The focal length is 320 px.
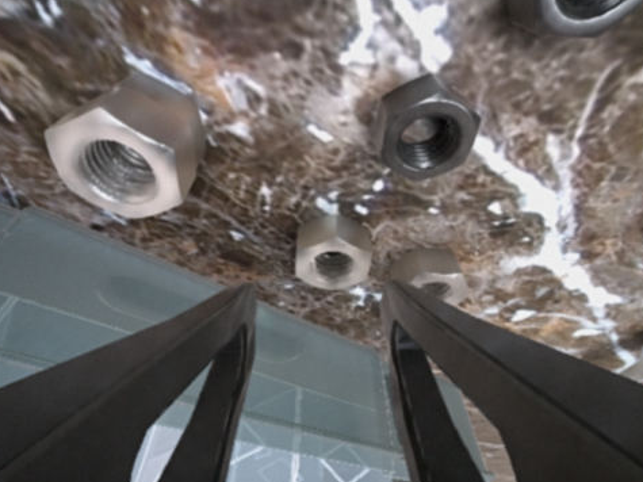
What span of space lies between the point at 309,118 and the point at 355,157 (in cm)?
1.7

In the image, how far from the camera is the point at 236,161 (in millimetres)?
88

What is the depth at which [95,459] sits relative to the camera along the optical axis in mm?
34

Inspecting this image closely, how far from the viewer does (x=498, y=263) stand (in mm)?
121

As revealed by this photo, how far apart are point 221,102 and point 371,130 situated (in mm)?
39

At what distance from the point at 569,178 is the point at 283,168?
8.3 centimetres

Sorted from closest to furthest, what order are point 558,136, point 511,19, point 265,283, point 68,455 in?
point 68,455, point 511,19, point 558,136, point 265,283

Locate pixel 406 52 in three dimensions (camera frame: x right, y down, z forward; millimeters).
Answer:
(19, -42, 67)

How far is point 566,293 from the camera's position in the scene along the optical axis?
0.14 meters

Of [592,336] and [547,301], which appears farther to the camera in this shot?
[592,336]

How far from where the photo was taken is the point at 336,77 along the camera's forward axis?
7.1 cm

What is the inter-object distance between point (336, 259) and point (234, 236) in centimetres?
3.7

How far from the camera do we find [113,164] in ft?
0.23

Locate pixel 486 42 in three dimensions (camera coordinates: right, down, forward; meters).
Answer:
(0.036, -0.043, 0.066)

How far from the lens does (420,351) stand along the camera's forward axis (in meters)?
0.09

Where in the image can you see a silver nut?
(349, 230)

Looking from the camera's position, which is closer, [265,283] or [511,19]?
[511,19]

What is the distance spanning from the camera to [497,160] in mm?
88
